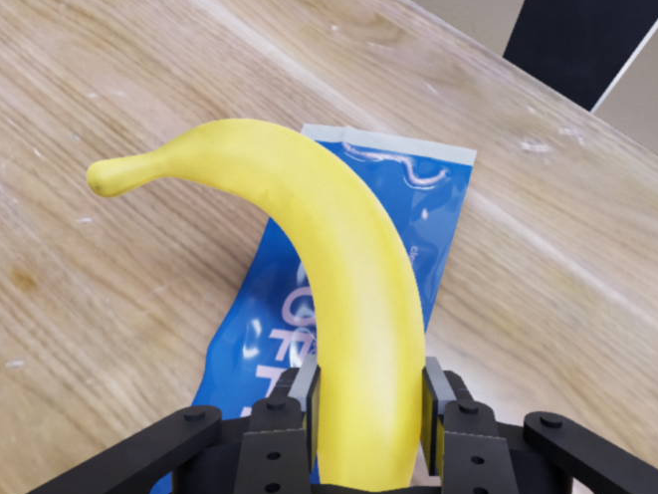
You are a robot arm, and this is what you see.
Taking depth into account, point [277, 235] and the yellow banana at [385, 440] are 168 mm apart.
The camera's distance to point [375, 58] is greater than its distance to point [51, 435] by 94 mm.
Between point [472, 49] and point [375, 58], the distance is 73 mm.
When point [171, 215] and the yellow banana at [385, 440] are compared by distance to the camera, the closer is the yellow banana at [385, 440].
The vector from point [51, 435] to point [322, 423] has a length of 180 mm.
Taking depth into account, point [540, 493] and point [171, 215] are 248 mm apart.
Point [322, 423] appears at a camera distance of 128 mm.
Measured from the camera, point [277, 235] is 267 mm away.
